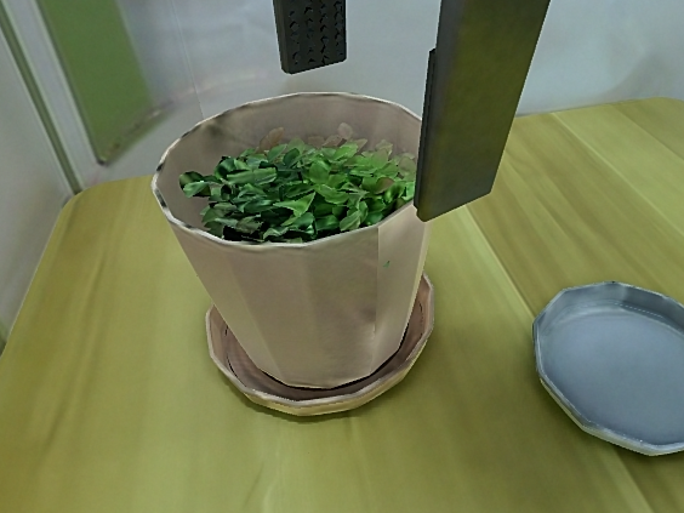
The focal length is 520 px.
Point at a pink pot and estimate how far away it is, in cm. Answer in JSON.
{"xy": [277, 233], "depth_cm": 21.0}
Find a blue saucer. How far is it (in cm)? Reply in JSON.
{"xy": [667, 394], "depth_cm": 28.5}
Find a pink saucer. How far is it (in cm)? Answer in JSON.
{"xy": [260, 382], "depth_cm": 29.8}
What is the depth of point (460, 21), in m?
0.103
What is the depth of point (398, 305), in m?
0.265
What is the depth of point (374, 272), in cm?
22.7
